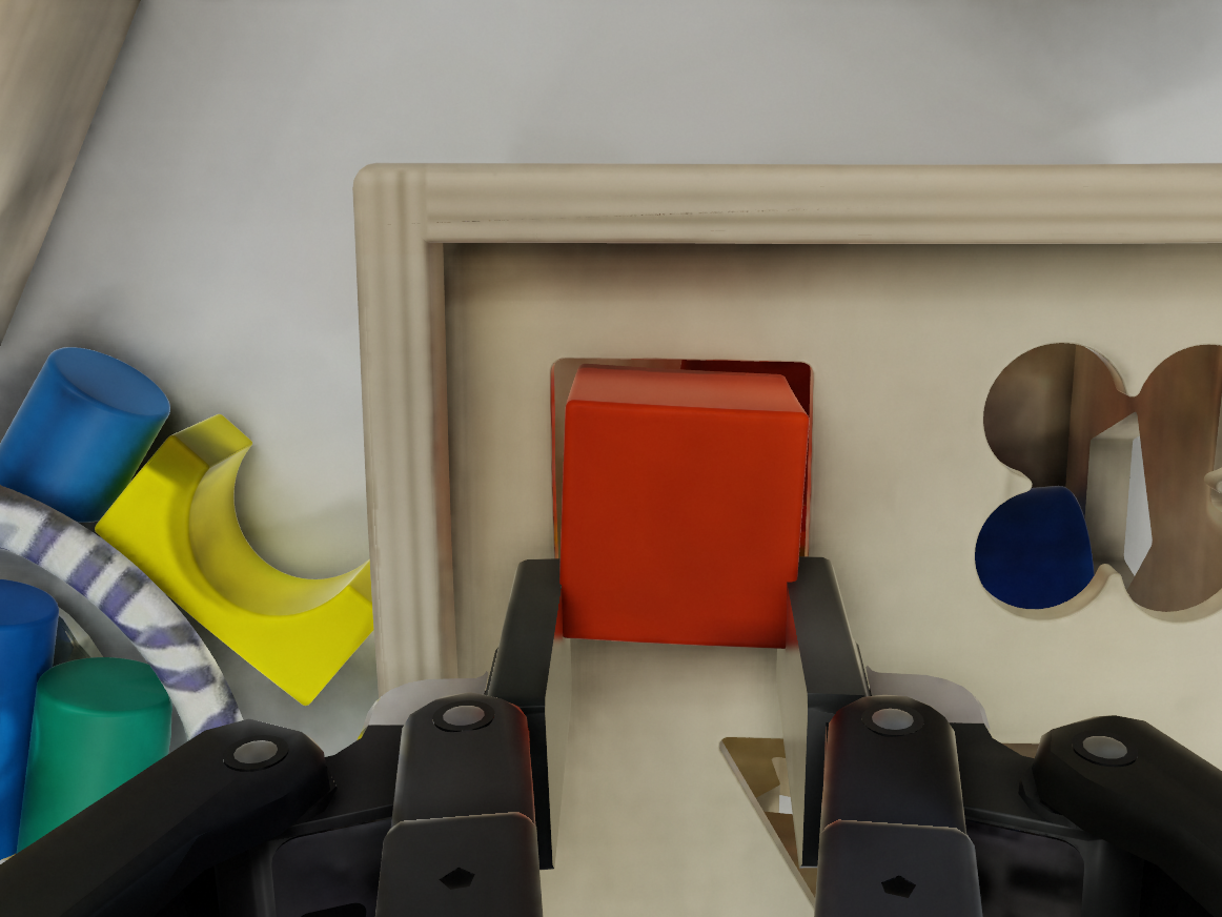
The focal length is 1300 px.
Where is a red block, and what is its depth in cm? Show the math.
Pixel: (694, 537)
Edge pixels: (561, 500), (802, 513)
Apparent span = √((802 − 561)² + (513 − 500)²) = 241 px
Actual span ≈ 2.9 cm
Distance = focal length × actual span / apparent span = 1300 × 2.9 / 241 = 15.6 cm
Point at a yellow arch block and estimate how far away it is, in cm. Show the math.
Pixel: (297, 622)
Edge pixels: (146, 462), (357, 648)
Apparent span = √((357 − 146)² + (648 − 462)²) = 281 px
Actual span ≈ 6.0 cm
Distance = focal length × actual span / apparent span = 1300 × 6.0 / 281 = 27.8 cm
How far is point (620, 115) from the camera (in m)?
0.289
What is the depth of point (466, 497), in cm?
17.7
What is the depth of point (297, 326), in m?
0.301
